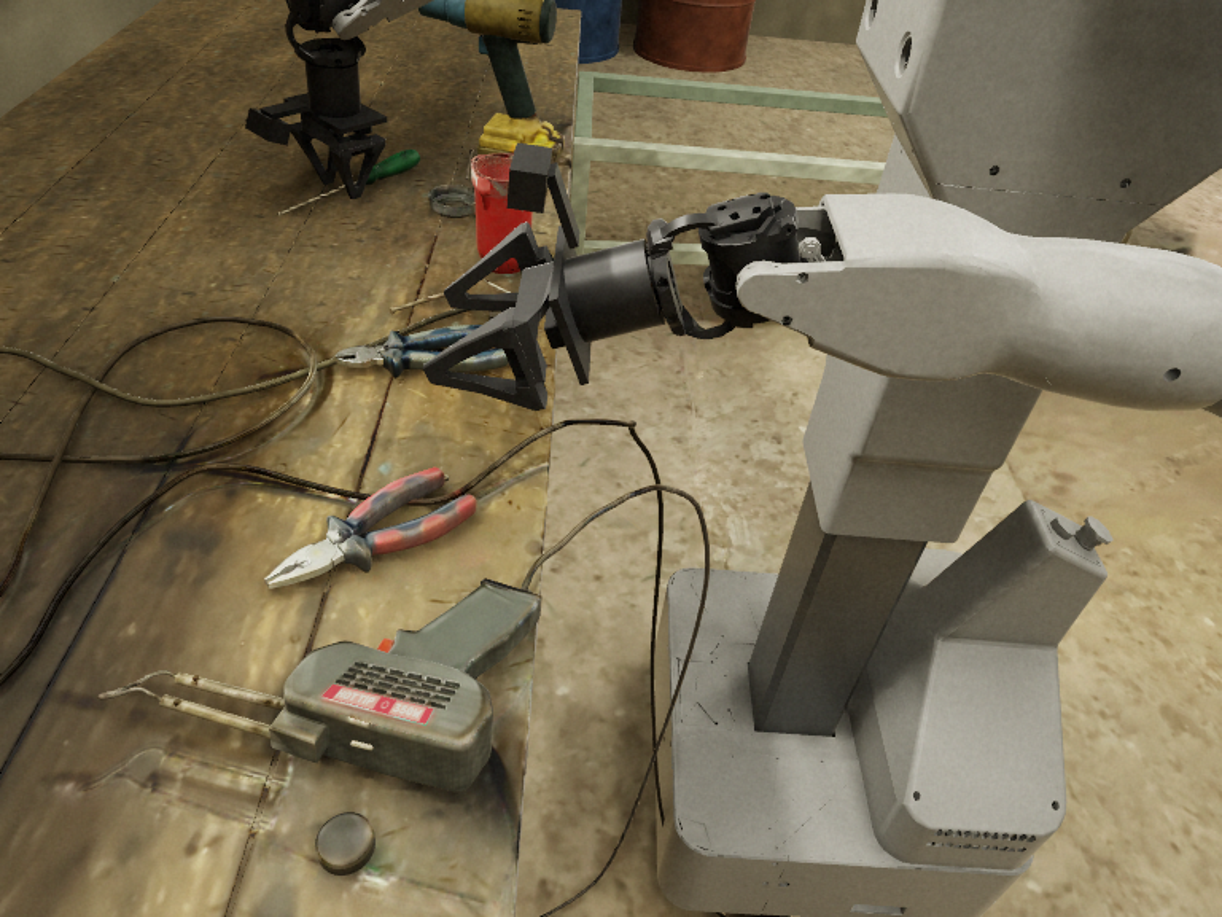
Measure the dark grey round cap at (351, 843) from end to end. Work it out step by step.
Actual span ~ 3.2 cm
Endpoints: (315, 843), (375, 843)
Span in pixels = 375 - 315 = 60 px
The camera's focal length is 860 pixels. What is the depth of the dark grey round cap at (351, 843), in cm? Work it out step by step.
Distance = focal length * actual span / span in pixels = 860 * 3.2 / 60 = 45.9 cm
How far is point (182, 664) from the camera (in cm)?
56.3
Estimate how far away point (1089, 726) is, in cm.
161.7
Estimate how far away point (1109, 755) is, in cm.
157.6
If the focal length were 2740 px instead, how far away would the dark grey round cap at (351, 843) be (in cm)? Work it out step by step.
Distance = focal length * actual span / span in pixels = 2740 * 3.2 / 60 = 146.1 cm
